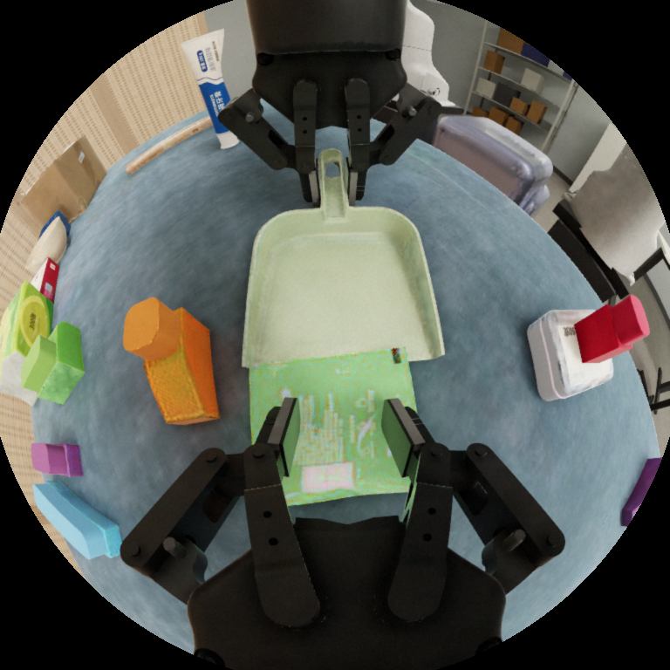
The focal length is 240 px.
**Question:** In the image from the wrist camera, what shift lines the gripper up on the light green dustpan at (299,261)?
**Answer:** Left: 30 millimeters / up: 75 millimeters

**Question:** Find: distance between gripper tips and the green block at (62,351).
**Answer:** About 266 millimeters

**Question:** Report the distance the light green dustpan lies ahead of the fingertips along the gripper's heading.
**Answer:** About 79 millimeters

